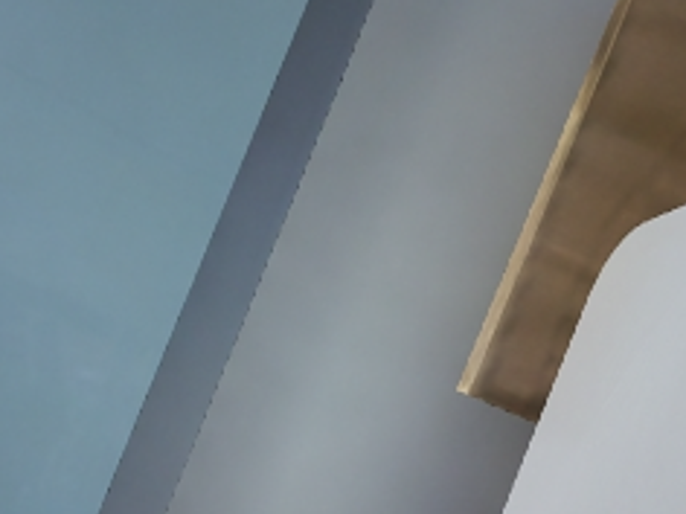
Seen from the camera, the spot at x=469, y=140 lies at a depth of 71.5 centimeters.
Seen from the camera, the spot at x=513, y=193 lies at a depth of 71.9 centimeters.
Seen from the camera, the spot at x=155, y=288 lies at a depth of 64.7 centimeters.
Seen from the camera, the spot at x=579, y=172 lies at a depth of 66.1 centimeters.
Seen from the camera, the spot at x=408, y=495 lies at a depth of 70.3 centimeters.
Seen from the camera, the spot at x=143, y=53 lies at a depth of 64.8 centimeters.
